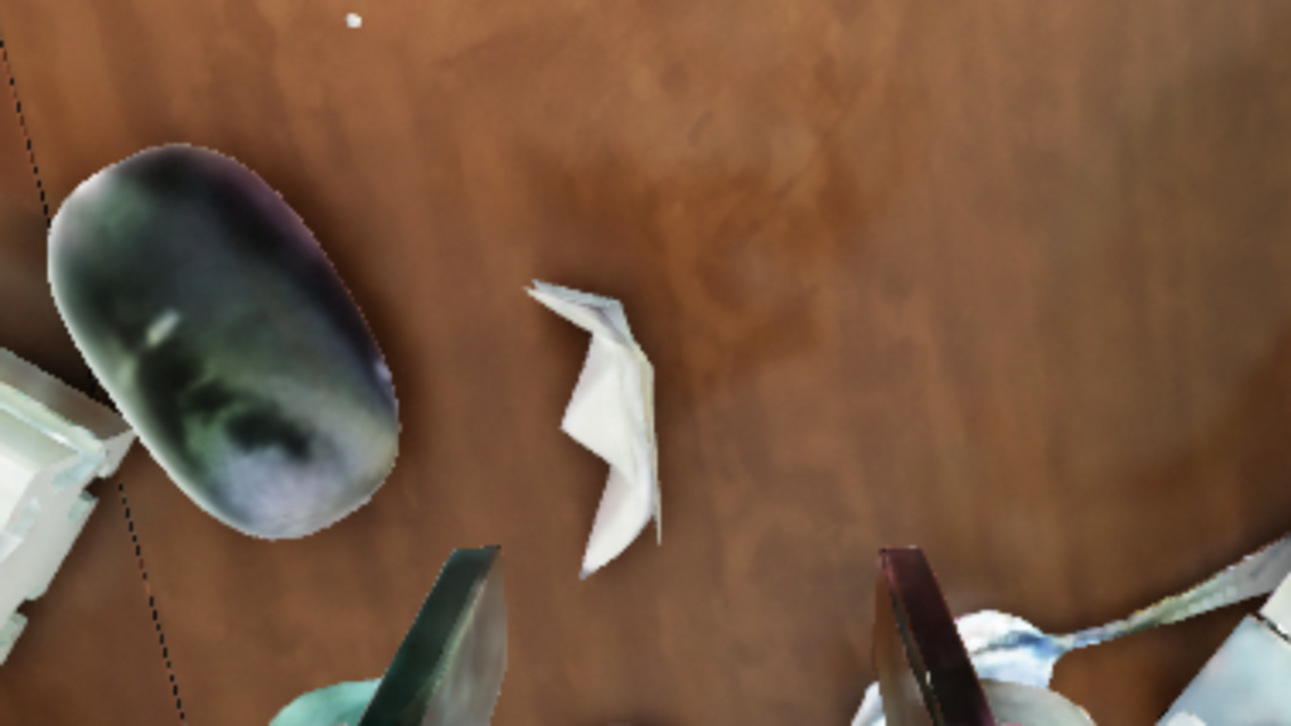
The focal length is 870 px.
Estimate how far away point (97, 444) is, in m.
0.218
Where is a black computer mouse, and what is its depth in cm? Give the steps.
Pixel: (270, 424)
Edges: (112, 167), (343, 514)
Apparent span = sqrt((343 - 112)**2 + (514 - 167)**2) = 417 px
Real span ~ 9.8 cm
Depth = focal length * real span / apparent span = 870 * 9.8 / 417 = 20.4 cm
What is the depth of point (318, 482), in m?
0.211
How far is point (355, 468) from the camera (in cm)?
21.5
